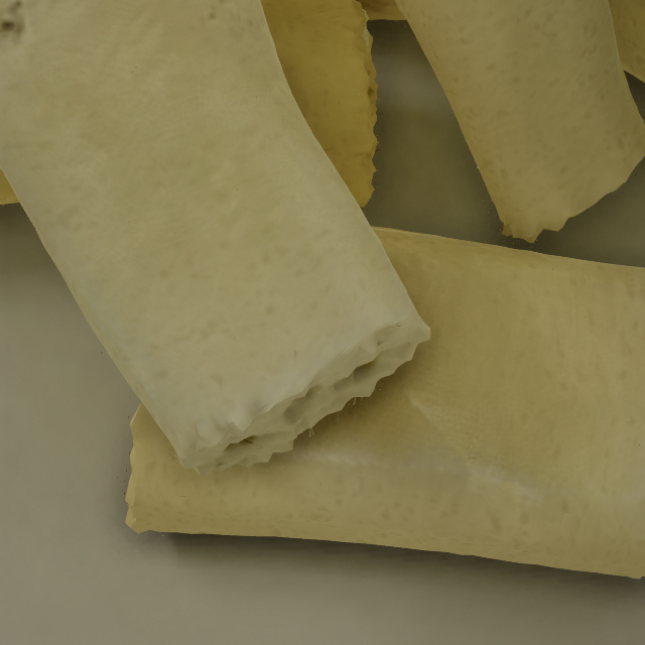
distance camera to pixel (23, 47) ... 43.8 cm.
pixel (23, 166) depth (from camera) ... 43.3 cm.
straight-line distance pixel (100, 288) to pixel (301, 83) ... 8.7 cm.
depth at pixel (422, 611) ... 49.1 cm.
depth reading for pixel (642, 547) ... 46.1 cm.
